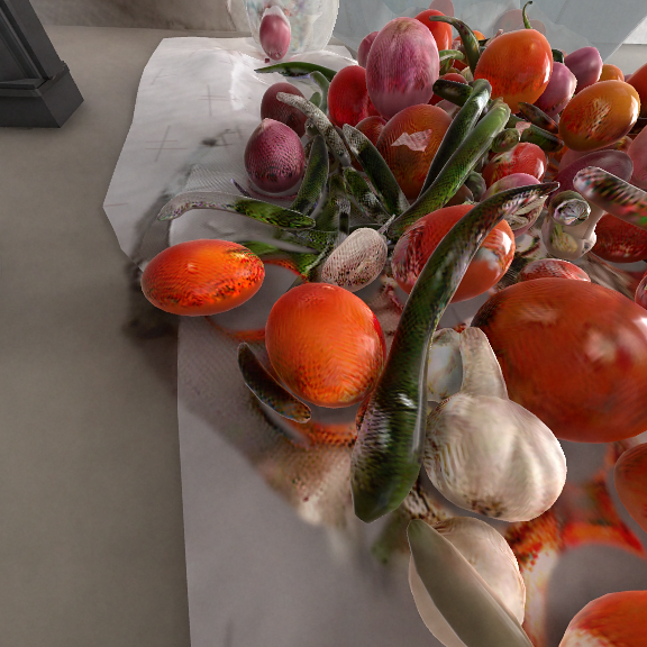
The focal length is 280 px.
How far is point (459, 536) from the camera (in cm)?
6.9
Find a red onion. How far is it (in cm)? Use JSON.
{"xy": [276, 30], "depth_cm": 33.6}
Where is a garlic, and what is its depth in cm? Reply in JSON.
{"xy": [501, 456], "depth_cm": 6.7}
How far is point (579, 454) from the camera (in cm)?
10.3
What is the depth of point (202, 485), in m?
0.088
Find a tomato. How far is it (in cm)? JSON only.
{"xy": [315, 333], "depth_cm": 8.1}
